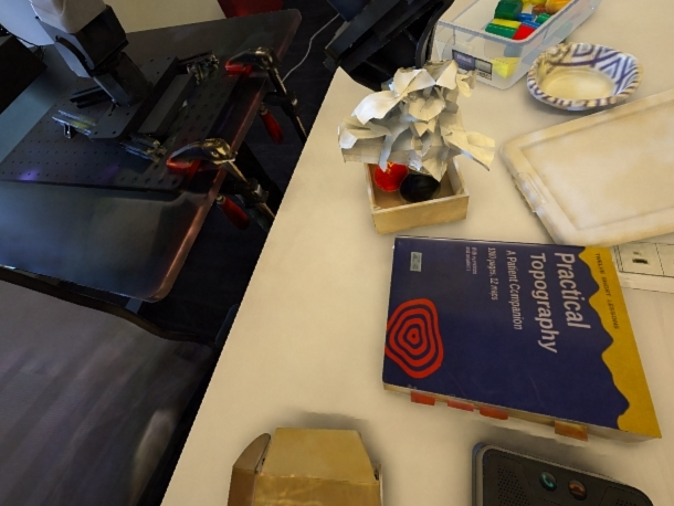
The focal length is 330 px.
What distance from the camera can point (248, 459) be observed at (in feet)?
1.260

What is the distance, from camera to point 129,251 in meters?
0.424

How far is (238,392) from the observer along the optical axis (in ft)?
1.552

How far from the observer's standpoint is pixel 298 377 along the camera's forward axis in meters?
0.462

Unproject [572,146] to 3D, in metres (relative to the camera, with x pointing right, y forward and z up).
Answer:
(0.344, 0.474, 0.168)

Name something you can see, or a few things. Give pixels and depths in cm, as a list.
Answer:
- blue book (493, 356): 37.5 cm
- crumpled paper (396, 113): 27.0 cm
- white flat tray (659, 139): 43.9 cm

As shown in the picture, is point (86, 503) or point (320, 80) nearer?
point (86, 503)

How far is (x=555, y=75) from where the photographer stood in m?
0.546

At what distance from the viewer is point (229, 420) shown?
46.2 cm

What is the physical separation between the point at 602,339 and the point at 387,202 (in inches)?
11.90

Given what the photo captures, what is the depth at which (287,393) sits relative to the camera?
0.457m

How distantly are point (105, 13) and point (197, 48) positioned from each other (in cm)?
26.3

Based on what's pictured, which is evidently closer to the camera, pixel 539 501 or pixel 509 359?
pixel 539 501

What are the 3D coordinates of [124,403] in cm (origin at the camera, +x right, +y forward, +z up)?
(-37.2, 60.9, -24.3)

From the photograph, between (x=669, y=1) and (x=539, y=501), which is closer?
(x=539, y=501)

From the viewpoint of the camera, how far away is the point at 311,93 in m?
1.822

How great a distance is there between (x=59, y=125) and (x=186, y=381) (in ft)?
1.887

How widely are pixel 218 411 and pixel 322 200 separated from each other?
0.340m
